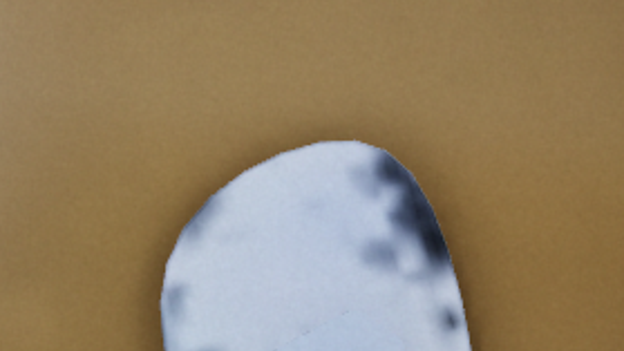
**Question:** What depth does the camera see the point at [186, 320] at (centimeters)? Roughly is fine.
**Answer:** 21

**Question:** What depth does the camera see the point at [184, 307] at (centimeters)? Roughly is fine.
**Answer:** 21

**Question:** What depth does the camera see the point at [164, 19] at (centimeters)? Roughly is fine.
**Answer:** 22

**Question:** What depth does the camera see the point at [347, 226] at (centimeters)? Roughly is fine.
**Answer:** 21

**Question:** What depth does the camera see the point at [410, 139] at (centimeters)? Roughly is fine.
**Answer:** 22

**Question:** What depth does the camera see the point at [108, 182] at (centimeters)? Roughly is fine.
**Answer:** 22

